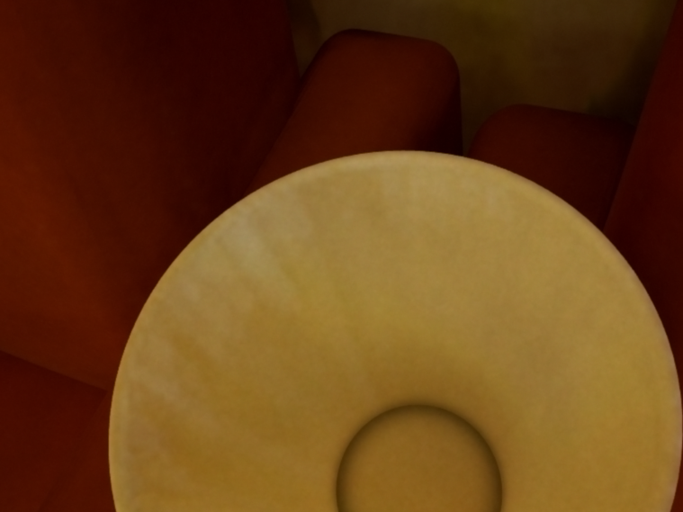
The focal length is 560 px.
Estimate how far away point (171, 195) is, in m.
0.211
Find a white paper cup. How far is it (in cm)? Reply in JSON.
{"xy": [449, 342], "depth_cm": 15.5}
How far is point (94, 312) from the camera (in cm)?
23.8
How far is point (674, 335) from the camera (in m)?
0.117
